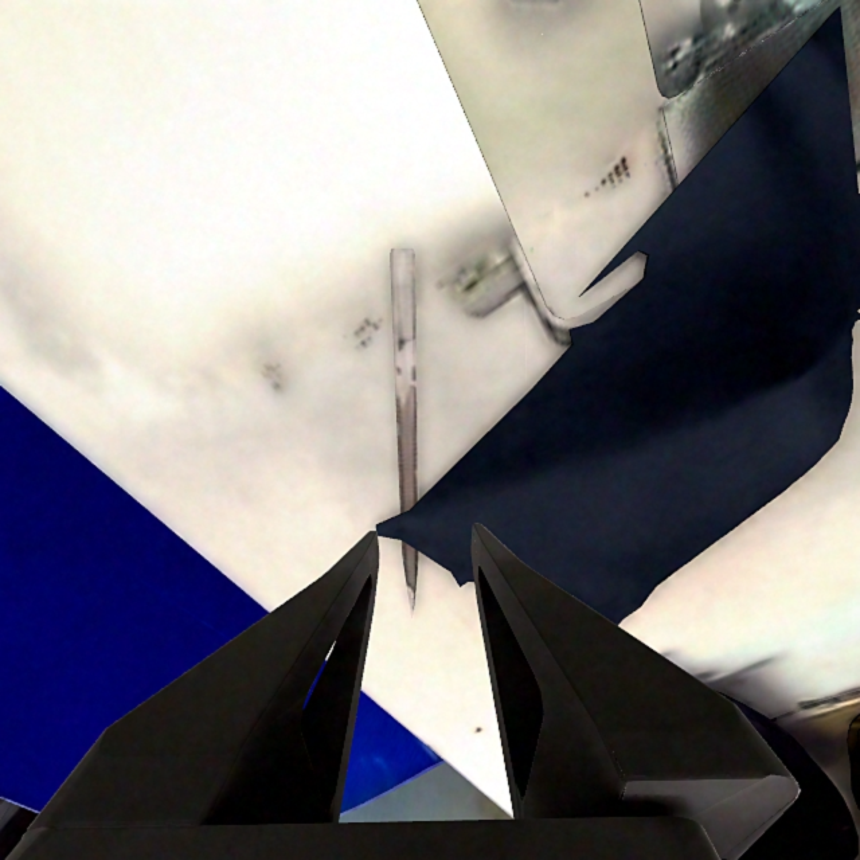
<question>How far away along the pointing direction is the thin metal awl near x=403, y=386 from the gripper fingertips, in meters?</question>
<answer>0.062 meters</answer>
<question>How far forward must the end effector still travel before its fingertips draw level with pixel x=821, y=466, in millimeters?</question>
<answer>63 millimeters</answer>
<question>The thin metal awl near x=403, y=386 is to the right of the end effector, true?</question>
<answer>nope</answer>
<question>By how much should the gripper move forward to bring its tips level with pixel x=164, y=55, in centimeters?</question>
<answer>6.7 centimeters</answer>
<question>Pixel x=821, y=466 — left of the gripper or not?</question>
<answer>nope</answer>
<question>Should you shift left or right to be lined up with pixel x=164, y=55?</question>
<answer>left</answer>
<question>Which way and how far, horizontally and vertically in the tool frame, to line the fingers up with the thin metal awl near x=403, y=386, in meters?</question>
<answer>left: 0.011 meters and up: 0.046 meters</answer>
